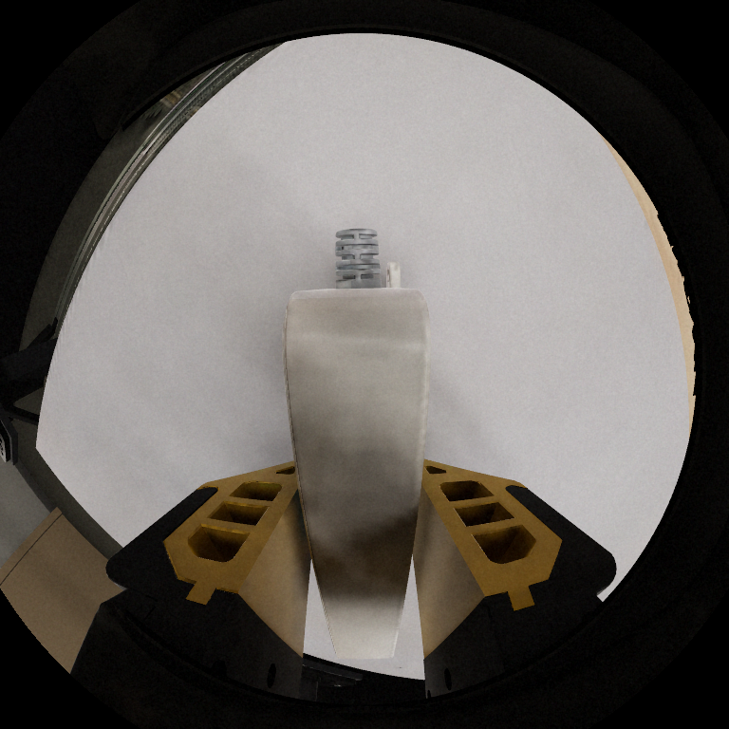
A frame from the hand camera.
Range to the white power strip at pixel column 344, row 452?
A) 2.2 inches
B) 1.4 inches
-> A) 2.2 inches
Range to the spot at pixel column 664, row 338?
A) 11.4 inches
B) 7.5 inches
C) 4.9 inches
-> C) 4.9 inches
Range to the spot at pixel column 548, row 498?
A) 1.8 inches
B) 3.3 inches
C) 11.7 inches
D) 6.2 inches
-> D) 6.2 inches
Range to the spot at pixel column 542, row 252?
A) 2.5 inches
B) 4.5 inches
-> B) 4.5 inches
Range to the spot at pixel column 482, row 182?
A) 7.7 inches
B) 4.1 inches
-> B) 4.1 inches
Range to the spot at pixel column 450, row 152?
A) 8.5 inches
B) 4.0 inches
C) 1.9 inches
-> B) 4.0 inches
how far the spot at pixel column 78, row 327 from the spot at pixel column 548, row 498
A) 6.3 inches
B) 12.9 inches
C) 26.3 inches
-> B) 12.9 inches
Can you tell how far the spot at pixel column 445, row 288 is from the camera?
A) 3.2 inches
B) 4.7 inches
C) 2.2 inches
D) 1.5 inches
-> B) 4.7 inches
